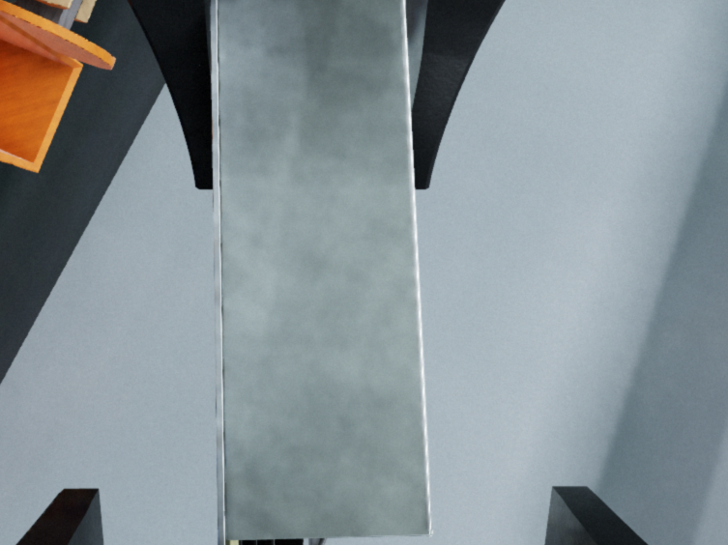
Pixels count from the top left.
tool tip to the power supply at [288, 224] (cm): 6
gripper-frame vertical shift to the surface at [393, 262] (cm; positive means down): -4
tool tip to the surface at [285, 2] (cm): 10
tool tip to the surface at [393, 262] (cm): 5
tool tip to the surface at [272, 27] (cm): 10
